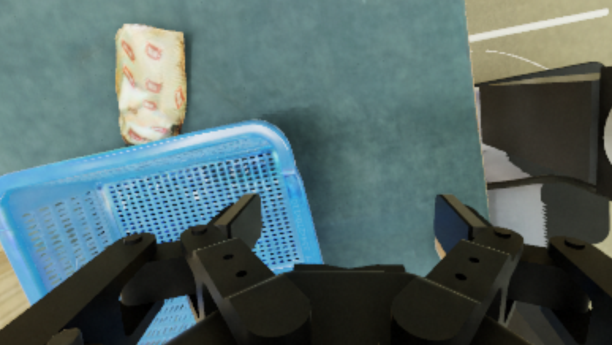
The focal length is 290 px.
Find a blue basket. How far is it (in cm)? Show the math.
Position in the image: (13, 192)
Edge pixels: (6, 253), (303, 188)
Size in pixels = sqrt((303 - 6)^2 + (253 - 188)^2) = 304 px
Physical size: about 35.3 cm
Depth = focal length * physical size / size in pixels = 290 * 35.3 / 304 = 33.7 cm
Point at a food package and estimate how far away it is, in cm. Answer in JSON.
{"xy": [162, 87], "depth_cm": 36.6}
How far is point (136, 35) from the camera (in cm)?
34.7
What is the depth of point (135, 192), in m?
0.420
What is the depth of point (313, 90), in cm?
38.6
